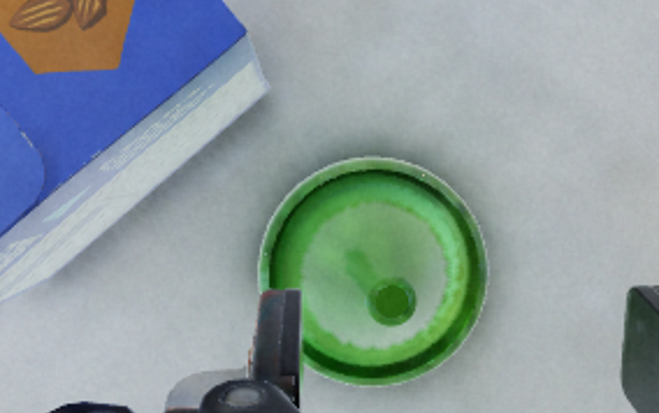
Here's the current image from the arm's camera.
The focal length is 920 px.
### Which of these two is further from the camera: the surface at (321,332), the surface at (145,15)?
surface at (321,332)

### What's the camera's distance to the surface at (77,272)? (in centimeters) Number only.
28.4

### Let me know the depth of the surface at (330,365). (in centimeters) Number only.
28.6

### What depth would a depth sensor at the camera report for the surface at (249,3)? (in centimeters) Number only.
28.2

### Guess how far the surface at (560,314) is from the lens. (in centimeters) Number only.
28.9

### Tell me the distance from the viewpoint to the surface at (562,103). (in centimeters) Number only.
28.6

